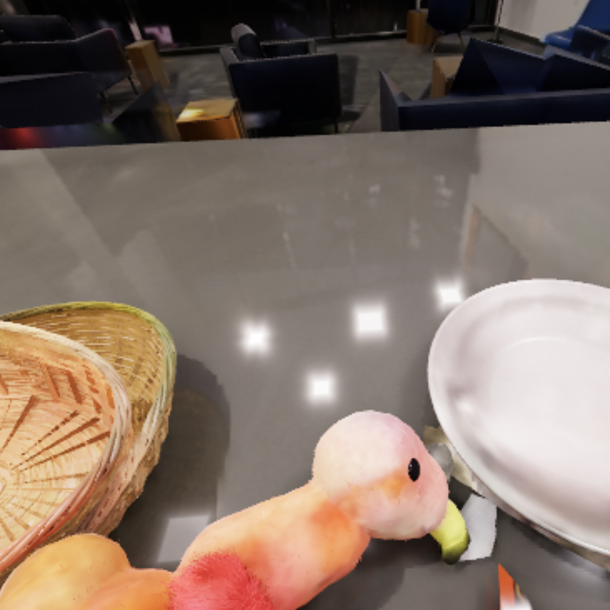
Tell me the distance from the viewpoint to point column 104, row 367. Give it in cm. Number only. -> 23.2
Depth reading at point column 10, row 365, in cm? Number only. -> 29.7
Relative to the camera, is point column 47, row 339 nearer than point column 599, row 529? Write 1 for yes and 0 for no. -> 0
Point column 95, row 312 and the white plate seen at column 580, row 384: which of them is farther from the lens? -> point column 95, row 312
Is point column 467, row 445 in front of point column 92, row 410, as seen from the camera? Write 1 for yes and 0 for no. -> 1
